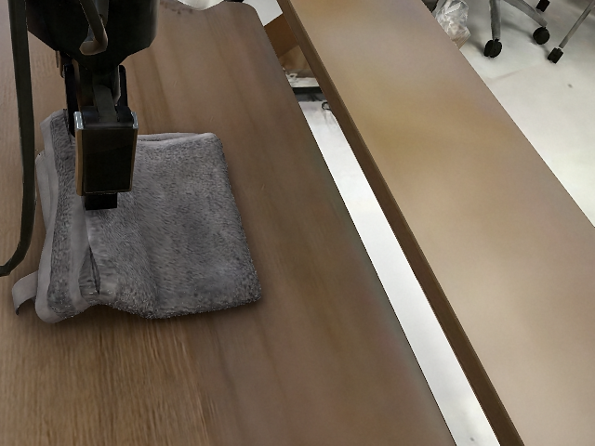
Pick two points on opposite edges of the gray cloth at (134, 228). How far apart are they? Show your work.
Physical span ≈ 15.8 cm
Endpoints: (42, 213), (249, 247)
Span in the image = sqrt((249 - 42)^2 + (247 - 213)^2) = 210 px
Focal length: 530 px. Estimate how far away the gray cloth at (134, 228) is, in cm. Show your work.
Depth = focal length * physical span / span in the image = 530 * 15.8 / 210 = 39.9 cm
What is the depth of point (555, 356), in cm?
29.0
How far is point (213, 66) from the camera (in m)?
0.58
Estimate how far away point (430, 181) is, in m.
0.35
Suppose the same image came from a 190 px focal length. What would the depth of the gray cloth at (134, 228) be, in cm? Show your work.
Depth = focal length * physical span / span in the image = 190 * 15.8 / 210 = 14.3 cm
